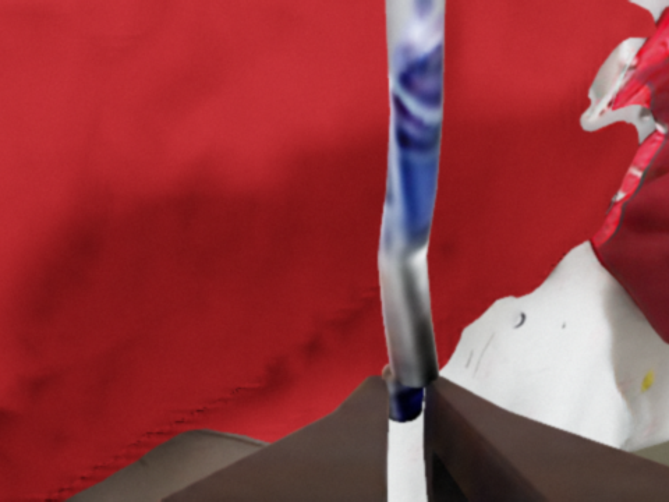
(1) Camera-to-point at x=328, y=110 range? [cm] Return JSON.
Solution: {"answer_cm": 23.2}
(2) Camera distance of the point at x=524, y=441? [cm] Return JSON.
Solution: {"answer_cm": 8.6}
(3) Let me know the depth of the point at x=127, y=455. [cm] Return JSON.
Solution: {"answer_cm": 25.8}
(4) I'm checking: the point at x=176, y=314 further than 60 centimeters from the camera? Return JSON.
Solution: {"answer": false}
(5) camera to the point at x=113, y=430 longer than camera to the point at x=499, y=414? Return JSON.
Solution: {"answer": true}
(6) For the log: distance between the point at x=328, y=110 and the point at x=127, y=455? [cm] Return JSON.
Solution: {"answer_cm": 12.7}
